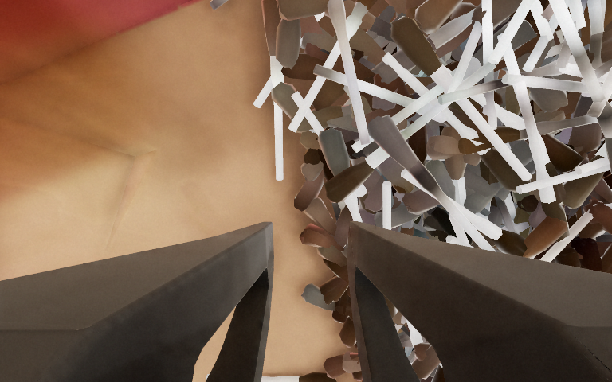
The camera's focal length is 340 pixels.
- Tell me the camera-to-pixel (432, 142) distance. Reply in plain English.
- Estimated at 10.3 cm.
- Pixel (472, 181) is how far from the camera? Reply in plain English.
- Somewhere near 10.7 cm.
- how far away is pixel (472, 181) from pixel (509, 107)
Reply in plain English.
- It comes to 2.4 cm.
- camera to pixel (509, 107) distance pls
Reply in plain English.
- The camera is 10.2 cm from pixel (509, 107).
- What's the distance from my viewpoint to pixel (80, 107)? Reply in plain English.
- Roughly 11.4 cm.
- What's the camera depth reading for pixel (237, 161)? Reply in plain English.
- I'd say 12.1 cm.
